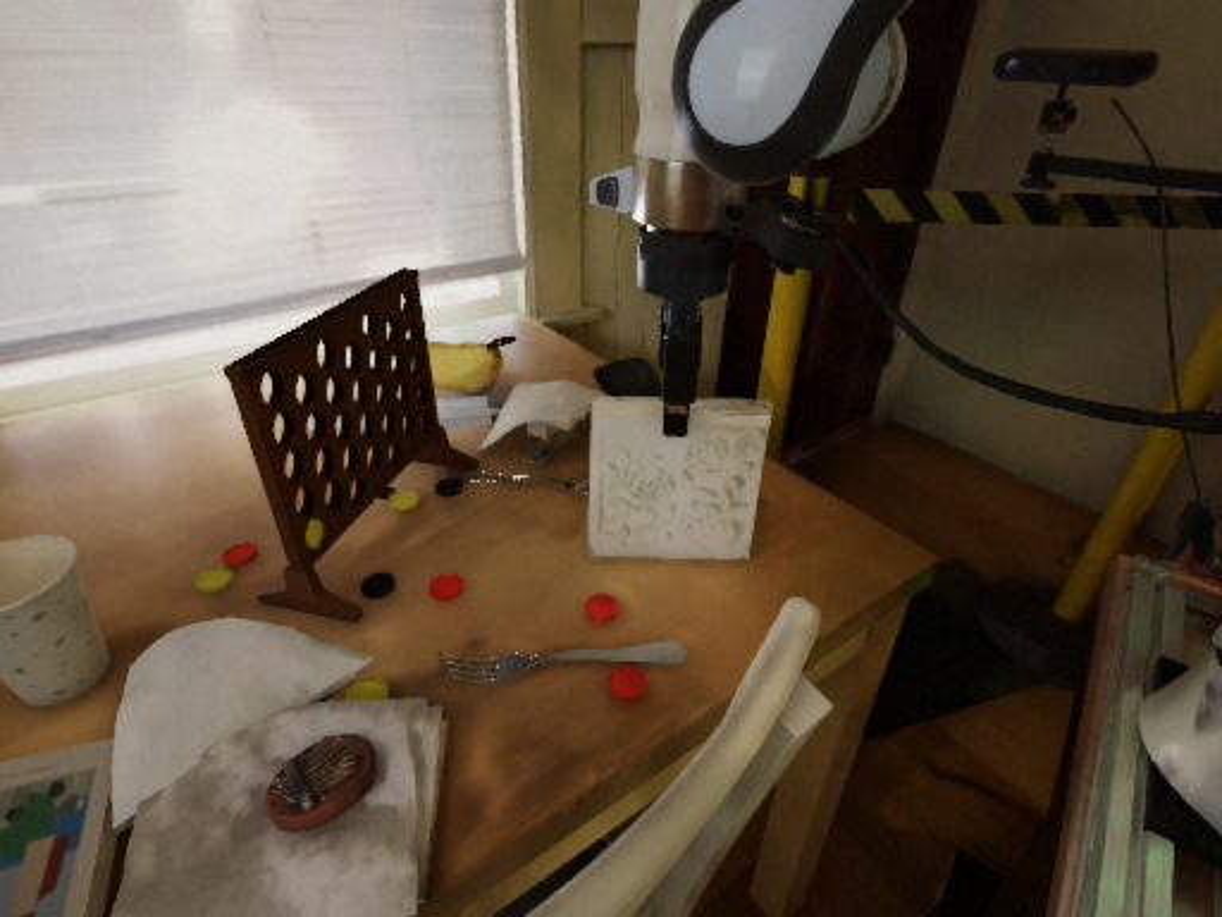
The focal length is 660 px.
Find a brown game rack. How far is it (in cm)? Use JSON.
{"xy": [287, 359], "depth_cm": 52.1}
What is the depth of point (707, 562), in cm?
67.1
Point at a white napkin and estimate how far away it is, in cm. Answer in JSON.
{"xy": [161, 715], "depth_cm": 48.0}
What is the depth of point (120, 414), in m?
0.914
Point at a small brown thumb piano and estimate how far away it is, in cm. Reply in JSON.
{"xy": [289, 805], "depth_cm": 41.7}
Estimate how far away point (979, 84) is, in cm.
188.8
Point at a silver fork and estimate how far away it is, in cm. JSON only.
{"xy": [657, 653], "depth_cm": 56.4}
